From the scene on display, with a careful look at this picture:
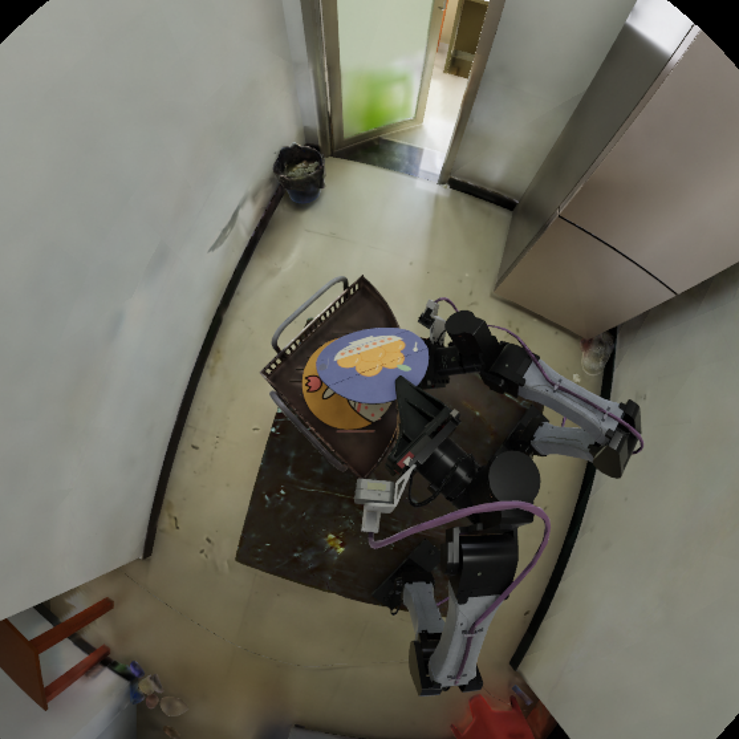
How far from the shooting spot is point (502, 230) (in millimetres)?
1823

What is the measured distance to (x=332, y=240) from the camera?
5.796ft

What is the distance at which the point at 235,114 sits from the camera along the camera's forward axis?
1069 millimetres

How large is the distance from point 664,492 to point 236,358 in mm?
2028

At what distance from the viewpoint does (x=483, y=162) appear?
1.594 meters

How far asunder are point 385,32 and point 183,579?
304.0 centimetres

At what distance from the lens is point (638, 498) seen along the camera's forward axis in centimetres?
108.8

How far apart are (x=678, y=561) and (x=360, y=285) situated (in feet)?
4.568

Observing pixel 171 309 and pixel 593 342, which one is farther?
pixel 593 342

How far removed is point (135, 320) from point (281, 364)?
0.807 m

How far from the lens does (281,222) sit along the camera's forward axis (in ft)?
5.863

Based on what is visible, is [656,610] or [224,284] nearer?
[656,610]

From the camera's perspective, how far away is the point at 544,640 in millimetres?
1195

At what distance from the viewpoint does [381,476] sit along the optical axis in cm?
84.7

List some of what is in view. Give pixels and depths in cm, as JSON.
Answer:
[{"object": "reddish-brown furniture", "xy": [56, 636], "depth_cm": 77.0}, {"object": "dark brown rack", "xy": [346, 445], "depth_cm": 55.6}, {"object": "waste bin", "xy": [301, 182], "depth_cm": 158.5}, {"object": "glass door", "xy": [380, 65], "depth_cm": 139.0}, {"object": "blue round mat", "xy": [372, 377], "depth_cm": 45.4}]

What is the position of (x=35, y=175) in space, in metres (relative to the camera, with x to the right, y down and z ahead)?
(-0.750, -0.464, 0.424)

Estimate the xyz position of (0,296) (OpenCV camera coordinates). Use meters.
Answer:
(-0.838, -0.190, 0.445)

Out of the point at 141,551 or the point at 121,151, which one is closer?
the point at 121,151
